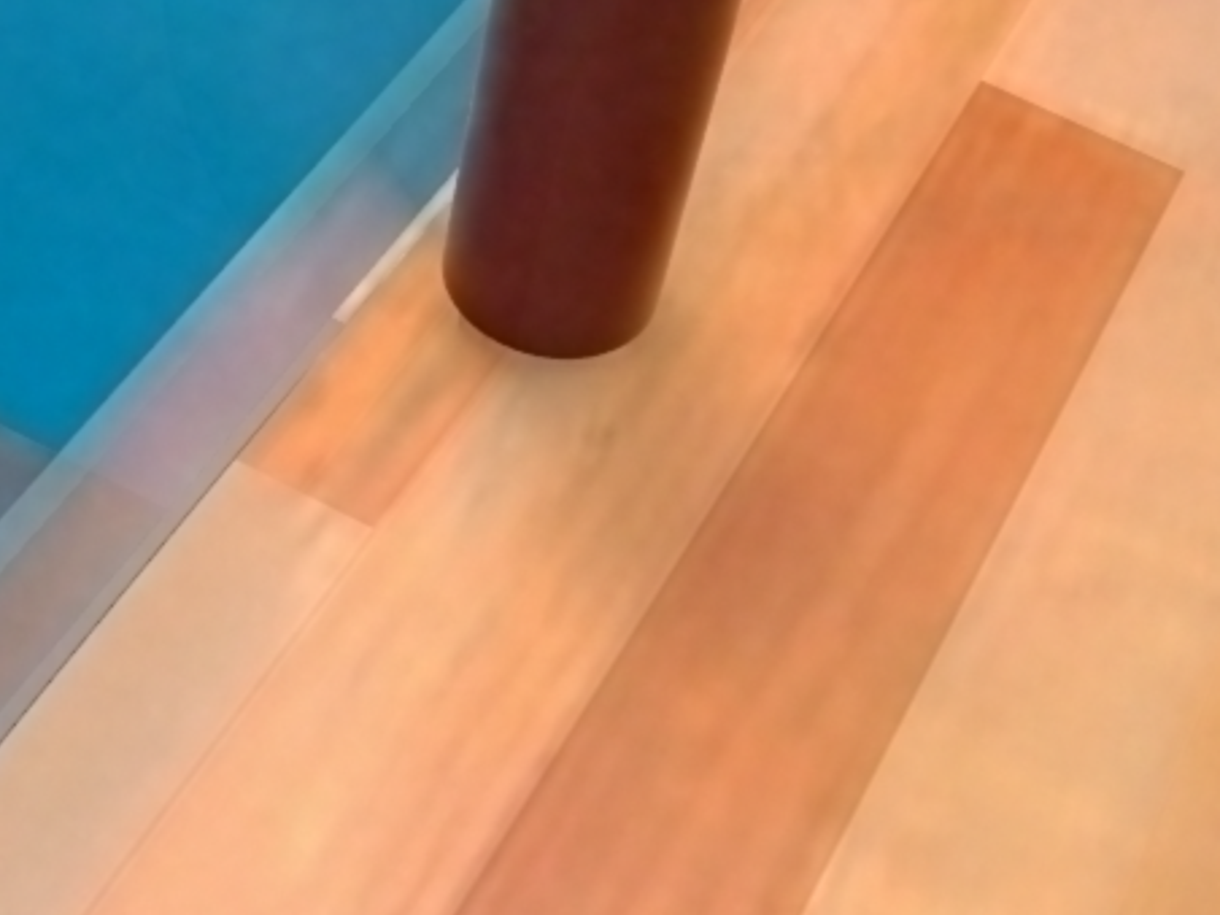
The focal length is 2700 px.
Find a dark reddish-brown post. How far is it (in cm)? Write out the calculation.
Location: (595, 182)
Opposite edges: (491, 1), (728, 46)
Size in pixels = √((728 − 491)² + (46 − 1)²) = 241 px
Real size ≈ 2.6 cm
Depth = focal length × real size ÷ size in pixels = 2700 × 2.6 ÷ 241 = 29.1 cm
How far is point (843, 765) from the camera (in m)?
0.288
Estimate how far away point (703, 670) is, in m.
0.293
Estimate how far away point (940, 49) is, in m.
0.373
